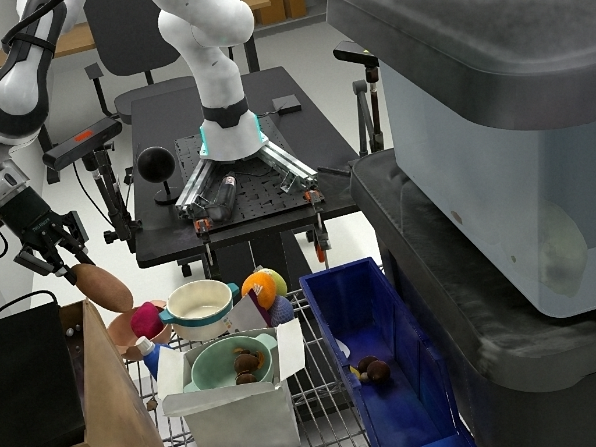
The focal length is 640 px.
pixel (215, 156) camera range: 164.7 centimeters.
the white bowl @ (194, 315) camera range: 125.2 centimeters.
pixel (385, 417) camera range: 95.8 centimeters.
